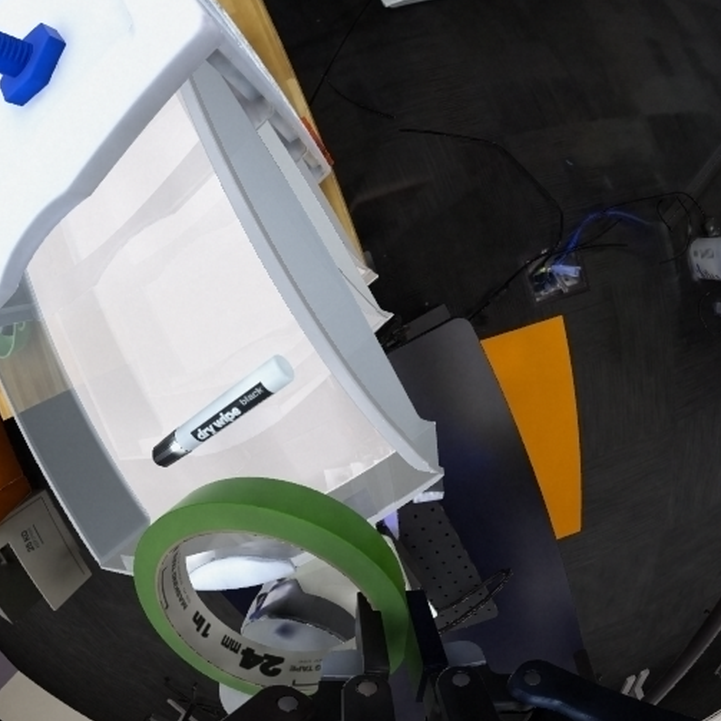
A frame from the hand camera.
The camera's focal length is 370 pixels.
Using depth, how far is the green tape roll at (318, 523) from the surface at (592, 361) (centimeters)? 126.6
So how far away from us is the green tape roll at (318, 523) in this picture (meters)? 0.099
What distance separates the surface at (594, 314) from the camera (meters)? 1.043
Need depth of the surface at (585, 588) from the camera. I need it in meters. 1.293
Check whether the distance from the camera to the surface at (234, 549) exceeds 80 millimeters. Yes.
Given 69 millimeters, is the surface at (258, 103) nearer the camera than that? No.
